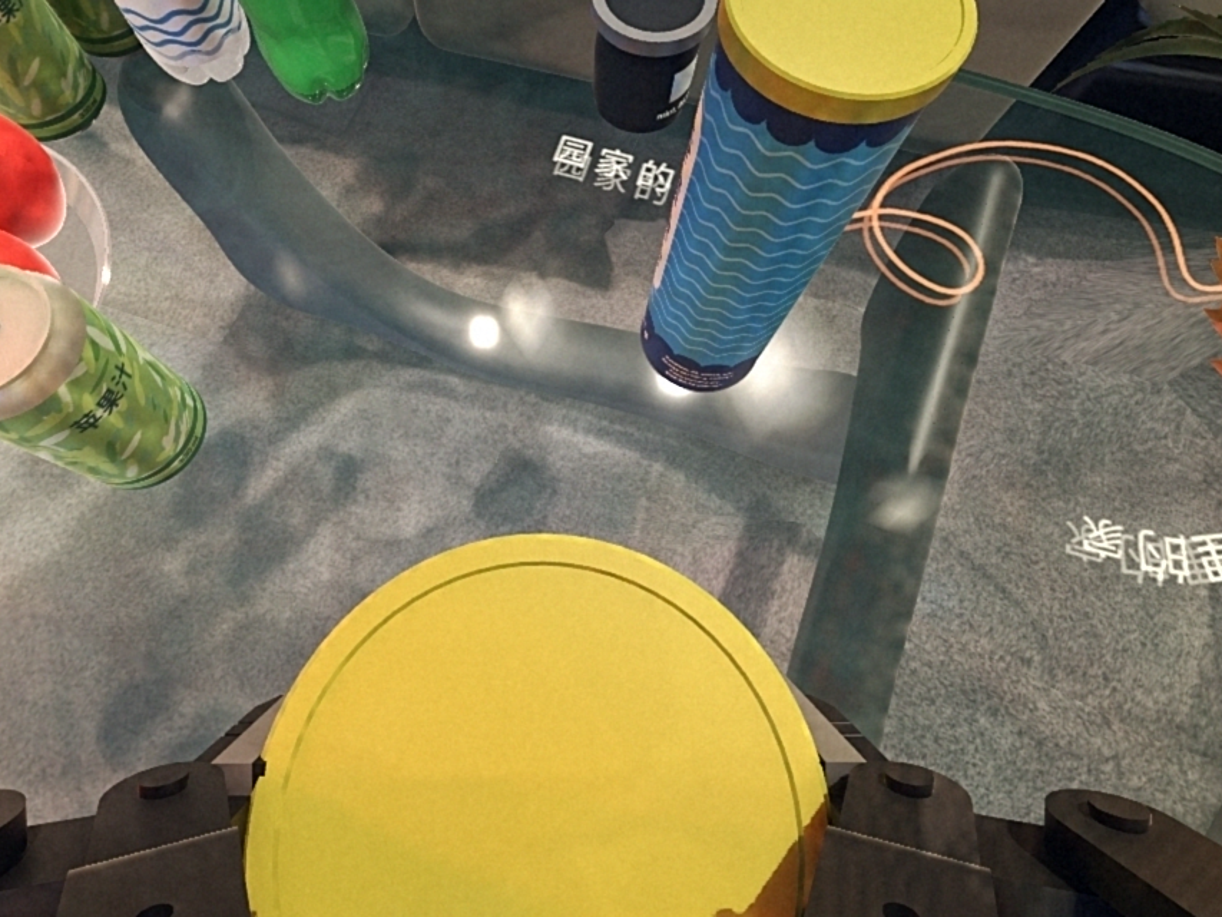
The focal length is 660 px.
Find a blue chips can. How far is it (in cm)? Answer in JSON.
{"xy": [780, 86], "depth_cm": 18.1}
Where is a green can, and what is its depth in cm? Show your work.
Pixel: (108, 400)
Edge pixels: (23, 449), (85, 300)
Apparent size = √((85 − 23)² + (449 − 300)²) = 161 px
True size ≈ 6.7 cm
Depth = focal length × true size ÷ apparent size = 660 × 6.7 ÷ 161 = 27.5 cm
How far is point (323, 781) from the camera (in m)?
0.081
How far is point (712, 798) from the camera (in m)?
0.080
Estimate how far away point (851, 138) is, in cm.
19.1
